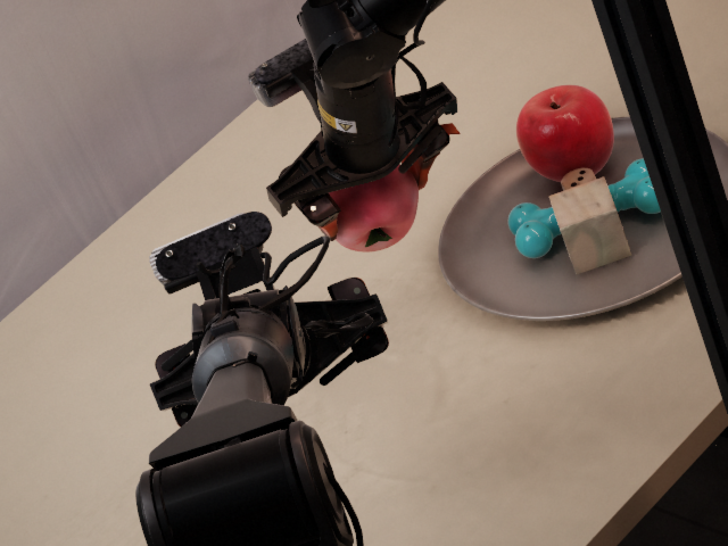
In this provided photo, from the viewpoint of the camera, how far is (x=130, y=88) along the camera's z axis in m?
2.402

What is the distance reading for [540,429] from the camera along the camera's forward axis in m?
1.909

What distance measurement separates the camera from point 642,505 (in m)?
1.830

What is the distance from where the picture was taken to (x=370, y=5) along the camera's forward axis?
5.851 feet

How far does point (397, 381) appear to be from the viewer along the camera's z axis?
6.596 feet

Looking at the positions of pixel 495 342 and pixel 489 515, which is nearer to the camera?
pixel 489 515

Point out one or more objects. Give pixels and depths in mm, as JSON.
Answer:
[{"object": "turquoise toy bone", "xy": [537, 237], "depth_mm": 2052}, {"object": "red toy apple", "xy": [548, 131], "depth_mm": 2092}, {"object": "plain wooden block", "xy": [596, 216], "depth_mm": 2006}]

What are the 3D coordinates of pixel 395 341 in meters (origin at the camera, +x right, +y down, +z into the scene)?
(0.025, 0.056, 2.052)

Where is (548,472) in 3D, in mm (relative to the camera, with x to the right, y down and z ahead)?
(137, 148, 1868)

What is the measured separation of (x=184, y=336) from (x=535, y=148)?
0.338 meters

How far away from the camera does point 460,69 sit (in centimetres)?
233.9

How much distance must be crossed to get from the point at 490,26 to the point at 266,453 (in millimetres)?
1142

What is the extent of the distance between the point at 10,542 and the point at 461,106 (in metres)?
0.589

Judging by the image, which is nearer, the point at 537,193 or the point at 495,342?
the point at 495,342

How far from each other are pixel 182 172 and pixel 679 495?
0.843m

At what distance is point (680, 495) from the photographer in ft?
9.546

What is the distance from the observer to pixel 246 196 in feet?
7.519

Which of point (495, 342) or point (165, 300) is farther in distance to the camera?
point (165, 300)
